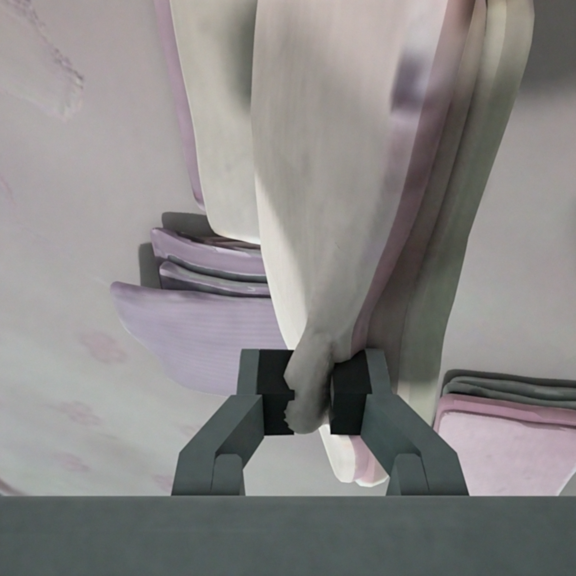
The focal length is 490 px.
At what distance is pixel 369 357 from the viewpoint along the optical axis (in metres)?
0.129

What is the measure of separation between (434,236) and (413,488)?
0.194 ft

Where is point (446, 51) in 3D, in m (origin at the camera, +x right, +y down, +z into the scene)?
(0.030, -0.045, 0.092)

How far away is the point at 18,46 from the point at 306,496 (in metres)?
0.366

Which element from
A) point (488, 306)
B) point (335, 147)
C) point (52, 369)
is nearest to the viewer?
point (335, 147)

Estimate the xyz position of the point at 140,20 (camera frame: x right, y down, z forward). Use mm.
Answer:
(-91, -165, 303)

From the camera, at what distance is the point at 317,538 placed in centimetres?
8.4

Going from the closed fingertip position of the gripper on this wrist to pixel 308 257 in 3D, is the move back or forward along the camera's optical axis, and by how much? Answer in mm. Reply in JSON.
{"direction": "forward", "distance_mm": 19}

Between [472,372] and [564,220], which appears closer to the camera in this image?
[564,220]

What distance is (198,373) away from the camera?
420 mm

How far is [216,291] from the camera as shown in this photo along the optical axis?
0.357 meters

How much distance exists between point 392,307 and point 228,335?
0.254 metres

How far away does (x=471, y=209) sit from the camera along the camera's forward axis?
0.121 metres

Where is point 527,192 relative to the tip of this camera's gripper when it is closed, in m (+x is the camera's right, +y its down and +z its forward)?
(0.145, -0.081, 0.171)

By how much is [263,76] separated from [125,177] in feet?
0.759

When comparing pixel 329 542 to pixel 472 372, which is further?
pixel 472 372

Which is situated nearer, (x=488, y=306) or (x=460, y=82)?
(x=460, y=82)

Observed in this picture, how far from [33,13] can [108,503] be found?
0.340m

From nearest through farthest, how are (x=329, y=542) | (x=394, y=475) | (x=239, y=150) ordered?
(x=329, y=542) < (x=394, y=475) < (x=239, y=150)

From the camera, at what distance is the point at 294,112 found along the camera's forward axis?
15.2 cm

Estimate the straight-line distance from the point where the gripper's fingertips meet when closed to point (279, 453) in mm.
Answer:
459

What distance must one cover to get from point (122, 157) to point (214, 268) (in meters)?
0.108

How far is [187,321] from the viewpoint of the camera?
36.9 cm

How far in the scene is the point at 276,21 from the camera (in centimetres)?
16.1

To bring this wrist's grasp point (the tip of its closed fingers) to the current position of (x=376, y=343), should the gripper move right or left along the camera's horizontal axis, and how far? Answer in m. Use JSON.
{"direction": "right", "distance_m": 0.018}

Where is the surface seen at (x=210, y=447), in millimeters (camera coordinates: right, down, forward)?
(-17, 35, 107)

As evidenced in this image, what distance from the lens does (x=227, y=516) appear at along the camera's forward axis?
0.088m
